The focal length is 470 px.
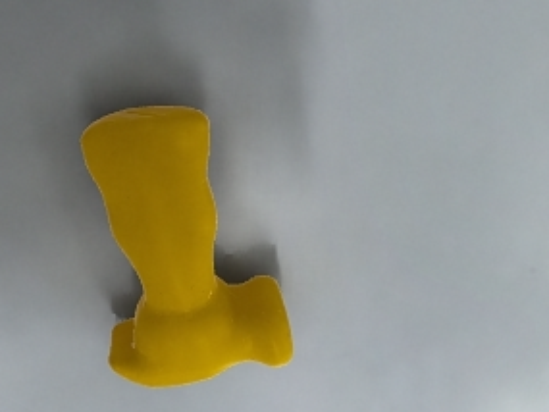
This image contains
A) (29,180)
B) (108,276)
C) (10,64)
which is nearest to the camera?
(10,64)

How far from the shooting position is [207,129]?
5.61 inches

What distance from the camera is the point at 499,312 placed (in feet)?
0.834

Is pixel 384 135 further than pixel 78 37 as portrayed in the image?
Yes

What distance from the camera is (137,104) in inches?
5.96

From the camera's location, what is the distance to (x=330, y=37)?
15.1 cm

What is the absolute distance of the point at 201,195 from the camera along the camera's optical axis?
0.148 metres

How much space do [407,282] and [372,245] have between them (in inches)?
1.35

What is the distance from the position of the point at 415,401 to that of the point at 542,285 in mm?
117

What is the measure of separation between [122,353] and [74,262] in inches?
1.65

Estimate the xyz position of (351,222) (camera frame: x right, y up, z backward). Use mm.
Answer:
(32, -7, -196)

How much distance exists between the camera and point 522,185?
0.203m

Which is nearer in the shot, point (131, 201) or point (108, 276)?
point (131, 201)

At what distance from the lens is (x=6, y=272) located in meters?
0.174

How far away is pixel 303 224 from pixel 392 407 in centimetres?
17.3

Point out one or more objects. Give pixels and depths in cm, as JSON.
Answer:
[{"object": "yellow toy hammer", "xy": [170, 233], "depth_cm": 14.6}]

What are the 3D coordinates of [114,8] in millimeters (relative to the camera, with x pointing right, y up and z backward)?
(-50, 63, -133)

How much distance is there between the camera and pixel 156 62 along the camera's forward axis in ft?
0.476
